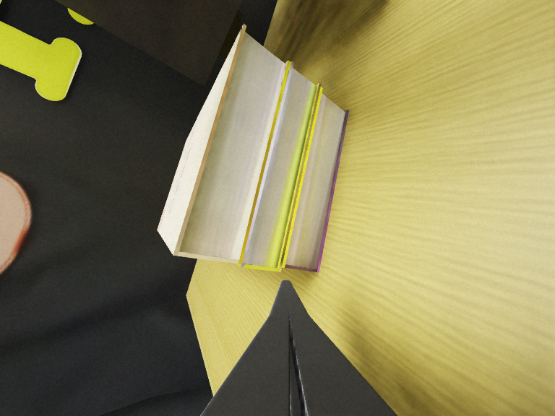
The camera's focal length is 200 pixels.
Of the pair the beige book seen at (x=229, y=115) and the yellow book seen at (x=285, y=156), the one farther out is the yellow book.
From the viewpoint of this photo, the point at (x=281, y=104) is 16 cm away.
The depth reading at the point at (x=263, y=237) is 15 cm.
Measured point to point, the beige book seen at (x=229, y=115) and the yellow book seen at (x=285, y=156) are 5 cm apart.
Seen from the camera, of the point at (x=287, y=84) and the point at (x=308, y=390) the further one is the point at (x=287, y=84).
